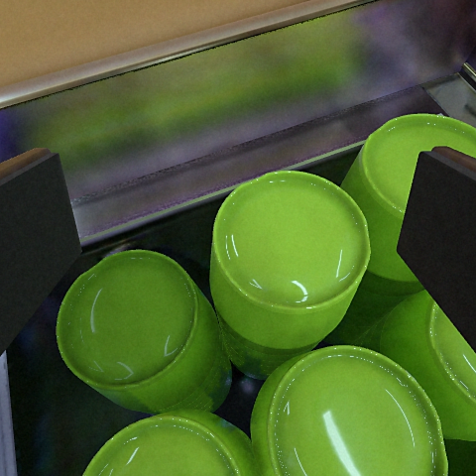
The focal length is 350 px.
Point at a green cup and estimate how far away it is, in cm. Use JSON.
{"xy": [284, 285], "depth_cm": 19.9}
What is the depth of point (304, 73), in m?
0.249
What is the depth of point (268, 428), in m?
0.191
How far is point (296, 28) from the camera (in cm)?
21.6
